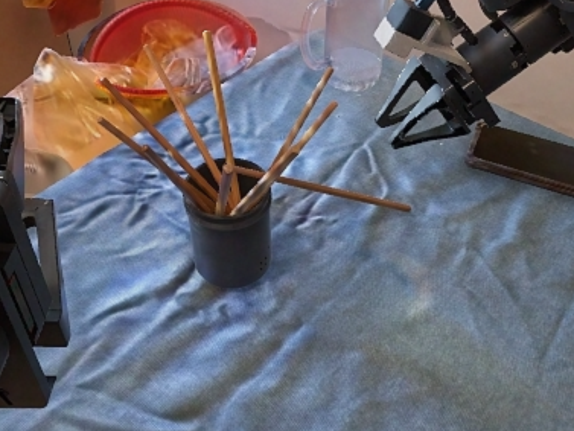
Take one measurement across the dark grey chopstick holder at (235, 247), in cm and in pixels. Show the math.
True span ≈ 7.3 cm
Opposite edges: (192, 243), (270, 236)
Apparent span = sqrt((270 - 192)^2 + (243 - 236)^2) = 78 px
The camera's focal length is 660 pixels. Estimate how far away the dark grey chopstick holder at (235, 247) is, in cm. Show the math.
Distance = focal length * true span / apparent span = 660 * 7.3 / 78 = 61.8 cm
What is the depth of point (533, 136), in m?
0.815
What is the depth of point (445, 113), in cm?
64.8
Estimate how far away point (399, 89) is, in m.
0.671
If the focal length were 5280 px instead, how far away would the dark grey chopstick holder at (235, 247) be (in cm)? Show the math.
Distance = focal length * true span / apparent span = 5280 * 7.3 / 78 = 494.2 cm
